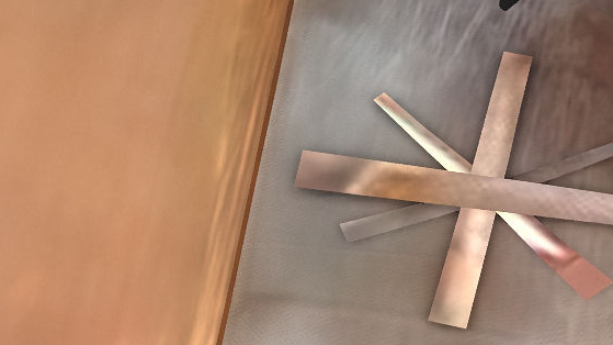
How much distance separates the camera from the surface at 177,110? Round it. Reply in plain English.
I'd estimate 164 cm.
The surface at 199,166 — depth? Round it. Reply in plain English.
I'd estimate 160 cm.
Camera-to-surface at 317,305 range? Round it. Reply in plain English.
150 cm.
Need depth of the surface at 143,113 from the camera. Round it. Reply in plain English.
Close to 164 cm.
